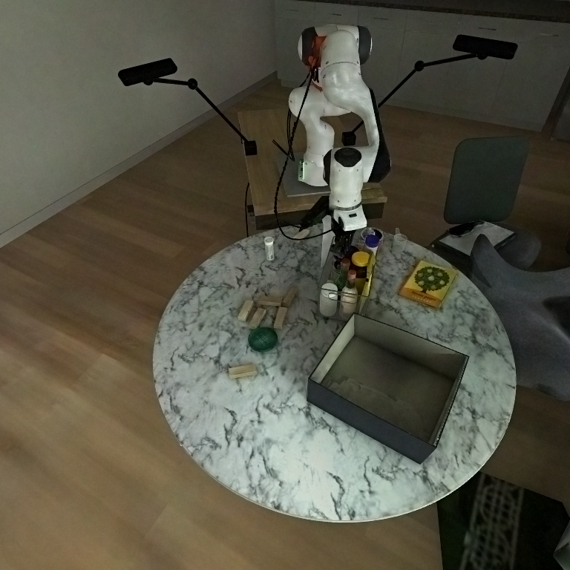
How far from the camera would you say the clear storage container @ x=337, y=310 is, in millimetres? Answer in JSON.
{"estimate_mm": 1205}
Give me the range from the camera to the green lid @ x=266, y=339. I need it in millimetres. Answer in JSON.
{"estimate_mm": 1183}
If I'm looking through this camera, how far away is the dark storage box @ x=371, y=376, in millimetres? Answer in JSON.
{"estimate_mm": 1088}
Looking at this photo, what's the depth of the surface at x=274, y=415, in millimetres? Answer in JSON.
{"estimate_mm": 1018}
